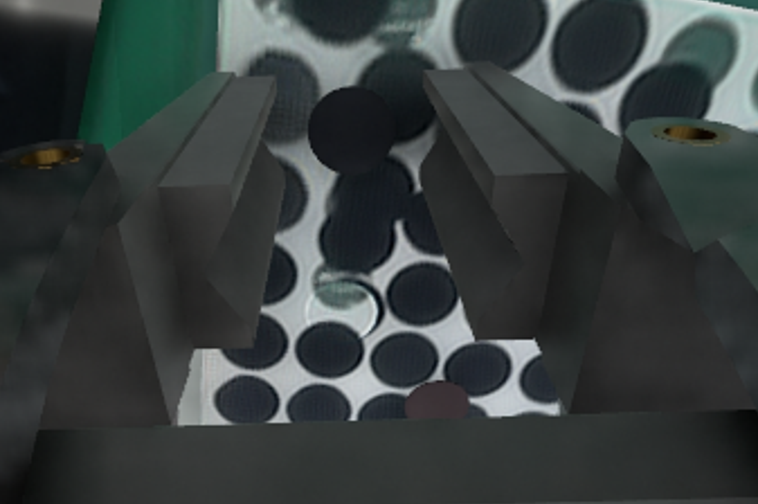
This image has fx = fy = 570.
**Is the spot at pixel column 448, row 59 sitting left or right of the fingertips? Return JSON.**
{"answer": "right"}

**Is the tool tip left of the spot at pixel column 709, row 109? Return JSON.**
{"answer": true}

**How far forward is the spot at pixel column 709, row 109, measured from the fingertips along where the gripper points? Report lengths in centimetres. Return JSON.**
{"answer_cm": 0.8}

